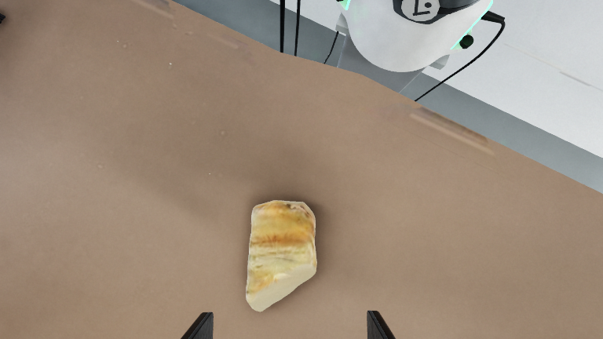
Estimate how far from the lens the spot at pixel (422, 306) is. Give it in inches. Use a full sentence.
The range from the camera to the spot at pixel (422, 306) is 9.2 in.
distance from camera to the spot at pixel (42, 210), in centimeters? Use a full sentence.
The distance from the camera to the spot at pixel (42, 210) is 24.0 cm.
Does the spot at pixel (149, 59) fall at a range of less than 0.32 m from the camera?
yep
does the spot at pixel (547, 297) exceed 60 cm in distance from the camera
nope
